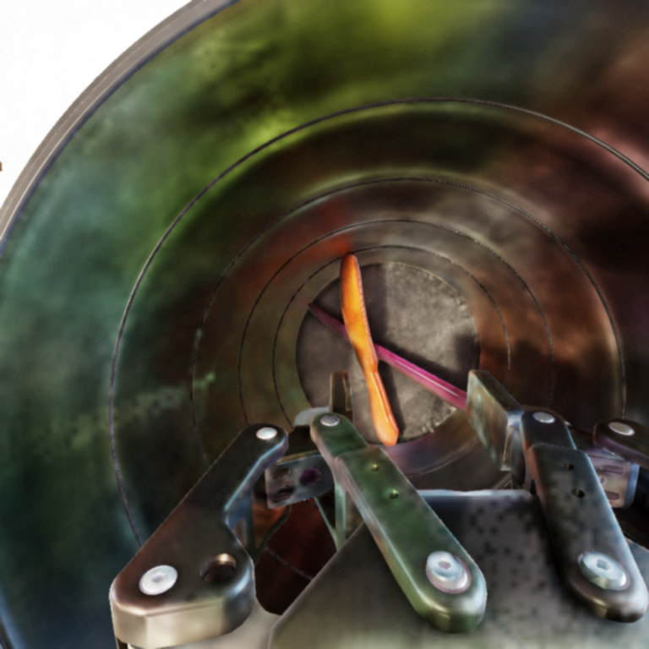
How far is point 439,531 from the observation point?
73 mm

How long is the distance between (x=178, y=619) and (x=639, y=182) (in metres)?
0.184

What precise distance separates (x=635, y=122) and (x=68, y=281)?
0.615ft

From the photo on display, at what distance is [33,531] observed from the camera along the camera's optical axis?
5.16 inches

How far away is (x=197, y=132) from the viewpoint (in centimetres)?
12.9

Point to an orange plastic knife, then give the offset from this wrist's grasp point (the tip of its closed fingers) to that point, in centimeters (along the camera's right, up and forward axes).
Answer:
(351, 280), offset (-1.2, 6.1, 14.9)

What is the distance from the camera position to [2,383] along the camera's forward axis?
0.397ft

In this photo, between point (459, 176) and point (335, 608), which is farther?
point (459, 176)

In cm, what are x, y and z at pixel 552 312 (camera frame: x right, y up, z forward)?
(13.6, 0.7, 24.0)

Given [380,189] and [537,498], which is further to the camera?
[380,189]

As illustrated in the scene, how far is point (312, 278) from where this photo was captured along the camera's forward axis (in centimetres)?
32.1

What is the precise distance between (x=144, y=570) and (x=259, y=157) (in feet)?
0.458

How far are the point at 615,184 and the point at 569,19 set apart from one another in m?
0.068

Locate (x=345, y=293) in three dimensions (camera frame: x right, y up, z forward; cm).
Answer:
(1.7, 2.5, 32.6)

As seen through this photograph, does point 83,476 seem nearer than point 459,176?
Yes

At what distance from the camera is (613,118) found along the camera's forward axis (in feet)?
0.421

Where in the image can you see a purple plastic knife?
[426,381]

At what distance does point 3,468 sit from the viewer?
124 mm

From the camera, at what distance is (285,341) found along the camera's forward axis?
0.341m
